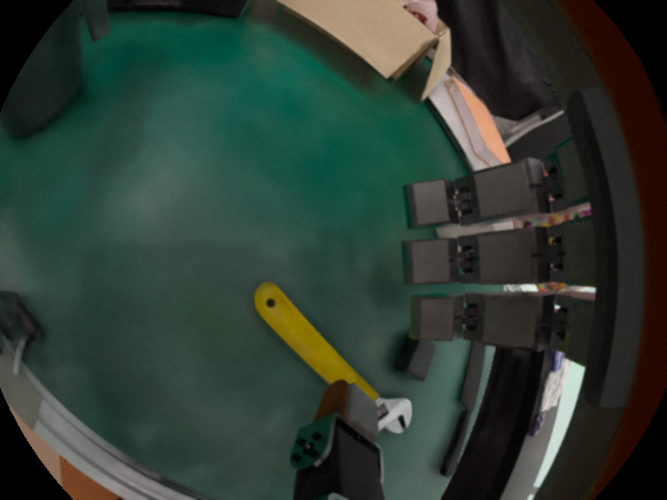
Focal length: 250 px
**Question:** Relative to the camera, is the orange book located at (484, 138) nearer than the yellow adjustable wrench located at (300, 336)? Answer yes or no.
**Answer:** no

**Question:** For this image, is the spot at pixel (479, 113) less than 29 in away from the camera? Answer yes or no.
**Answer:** yes

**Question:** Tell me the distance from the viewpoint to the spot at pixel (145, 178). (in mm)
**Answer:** 152 mm from the camera.

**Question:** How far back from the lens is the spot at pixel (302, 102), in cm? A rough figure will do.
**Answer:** Looks like 25 cm.

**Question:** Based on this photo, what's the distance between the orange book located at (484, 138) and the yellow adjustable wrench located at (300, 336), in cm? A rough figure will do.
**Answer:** 49 cm or so.

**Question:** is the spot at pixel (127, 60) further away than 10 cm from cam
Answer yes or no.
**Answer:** yes

